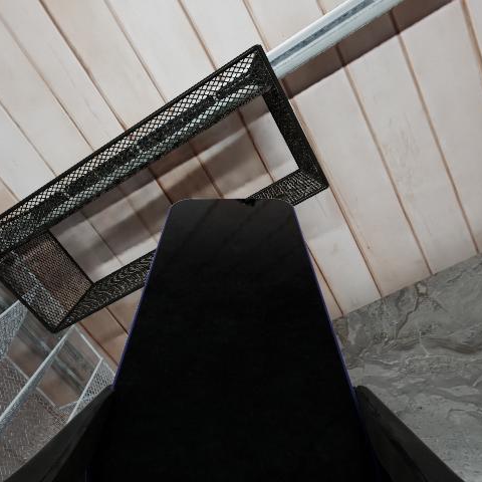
the black wire basket at (278, 96) L/R of the jaws:
right
fingertip plane to the black wire basket at (278, 96):
24 cm
